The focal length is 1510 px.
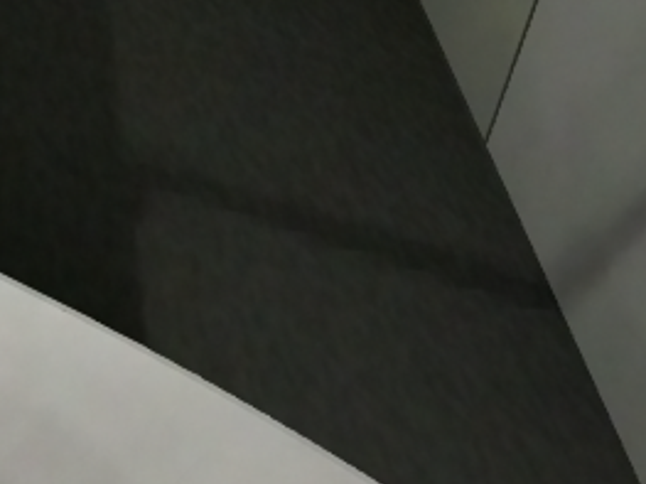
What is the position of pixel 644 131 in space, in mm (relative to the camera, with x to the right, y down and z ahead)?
(317, -109, 1476)

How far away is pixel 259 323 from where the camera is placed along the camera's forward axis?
4.915 feet

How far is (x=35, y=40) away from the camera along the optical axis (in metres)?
1.83

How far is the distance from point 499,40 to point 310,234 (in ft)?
1.30

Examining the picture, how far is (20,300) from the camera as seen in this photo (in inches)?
10.51

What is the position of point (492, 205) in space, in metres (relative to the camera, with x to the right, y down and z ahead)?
(0.201, -0.044, 1.785)

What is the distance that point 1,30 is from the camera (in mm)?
1833

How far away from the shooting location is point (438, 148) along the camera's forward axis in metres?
1.86

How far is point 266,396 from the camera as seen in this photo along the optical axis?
1.41m

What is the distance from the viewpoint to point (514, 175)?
1.78 metres

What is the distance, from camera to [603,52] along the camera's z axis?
1582 millimetres

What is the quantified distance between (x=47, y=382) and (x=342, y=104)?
1653 mm

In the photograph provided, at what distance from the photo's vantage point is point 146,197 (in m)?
1.63

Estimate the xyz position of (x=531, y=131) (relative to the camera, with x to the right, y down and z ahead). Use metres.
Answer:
(0.242, -0.128, 1.741)
